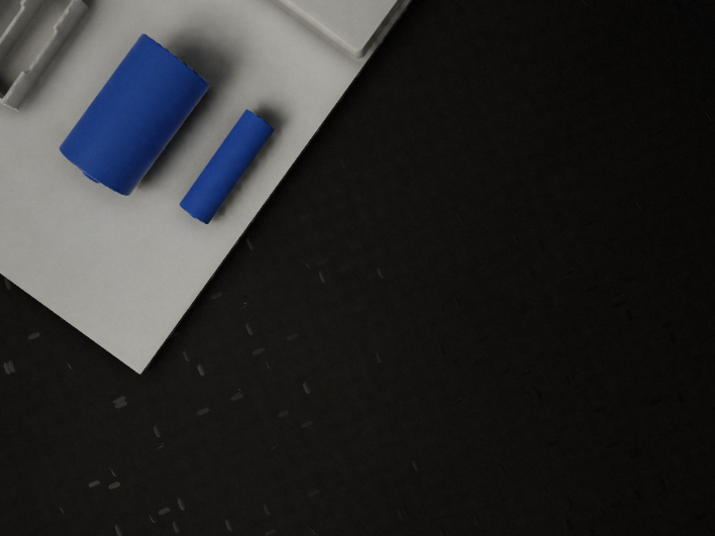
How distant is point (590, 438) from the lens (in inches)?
12.88

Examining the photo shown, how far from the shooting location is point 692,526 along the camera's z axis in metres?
0.328

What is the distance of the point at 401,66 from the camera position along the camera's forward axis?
1.057 ft

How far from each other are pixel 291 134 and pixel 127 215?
0.080 meters

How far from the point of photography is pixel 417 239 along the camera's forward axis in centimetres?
32.5

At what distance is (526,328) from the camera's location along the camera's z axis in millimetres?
326

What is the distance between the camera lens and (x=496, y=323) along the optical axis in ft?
1.069

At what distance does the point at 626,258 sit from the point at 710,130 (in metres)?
0.067

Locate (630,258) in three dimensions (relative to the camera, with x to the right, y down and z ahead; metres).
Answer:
(0.121, -0.004, 0.324)

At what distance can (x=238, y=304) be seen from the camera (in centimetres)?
32.7

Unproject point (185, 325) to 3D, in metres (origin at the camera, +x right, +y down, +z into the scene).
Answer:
(-0.077, 0.026, 0.328)

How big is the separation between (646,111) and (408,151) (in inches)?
4.17

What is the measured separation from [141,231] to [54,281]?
1.75 inches

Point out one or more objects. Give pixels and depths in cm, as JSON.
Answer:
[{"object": "thin blue rod", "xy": [215, 190], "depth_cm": 30.4}, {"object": "thick blue cylinder", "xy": [108, 123], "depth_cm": 28.5}]

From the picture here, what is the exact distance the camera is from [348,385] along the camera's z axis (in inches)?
12.91
